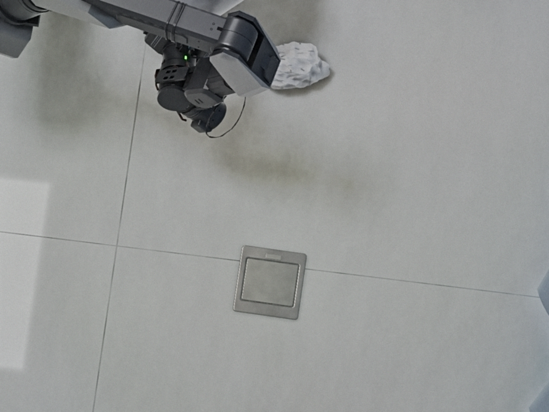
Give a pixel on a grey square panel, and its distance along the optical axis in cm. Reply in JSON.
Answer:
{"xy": [245, 305], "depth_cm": 394.4}

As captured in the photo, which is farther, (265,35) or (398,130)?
(398,130)

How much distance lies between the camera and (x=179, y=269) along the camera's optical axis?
3.963 meters

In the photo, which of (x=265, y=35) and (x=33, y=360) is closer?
(x=265, y=35)

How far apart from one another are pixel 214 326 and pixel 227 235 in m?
0.166

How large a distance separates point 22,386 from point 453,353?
758mm

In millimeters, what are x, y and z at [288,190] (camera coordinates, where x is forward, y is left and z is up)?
(3999, -24, 28)

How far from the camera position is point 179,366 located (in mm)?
3920

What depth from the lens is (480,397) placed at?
3.911m

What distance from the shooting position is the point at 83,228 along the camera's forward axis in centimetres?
398.0

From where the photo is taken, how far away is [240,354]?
3926 millimetres

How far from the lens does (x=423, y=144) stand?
402.1 centimetres

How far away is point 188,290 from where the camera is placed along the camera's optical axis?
3953mm

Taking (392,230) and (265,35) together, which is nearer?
(265,35)

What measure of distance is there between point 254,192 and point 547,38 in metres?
0.607

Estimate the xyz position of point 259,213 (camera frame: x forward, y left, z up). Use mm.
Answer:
(3988, 26, -13)

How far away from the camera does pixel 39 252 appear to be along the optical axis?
3.968 meters

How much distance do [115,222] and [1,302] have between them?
0.246m
